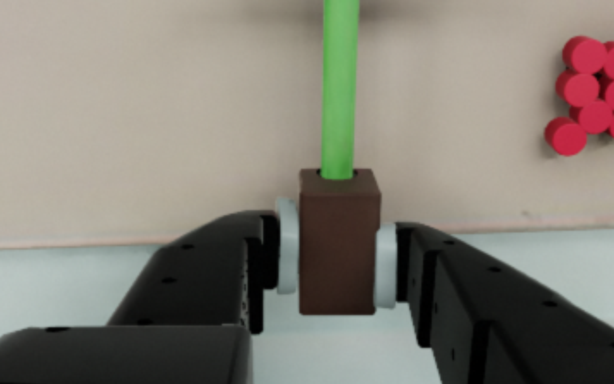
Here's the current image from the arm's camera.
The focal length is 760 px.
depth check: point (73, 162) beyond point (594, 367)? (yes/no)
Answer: Yes.
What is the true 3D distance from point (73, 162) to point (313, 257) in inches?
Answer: 2.1 in.
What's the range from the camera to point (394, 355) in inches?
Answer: 6.7 in.
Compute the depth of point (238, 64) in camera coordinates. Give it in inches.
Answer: 5.2 in.
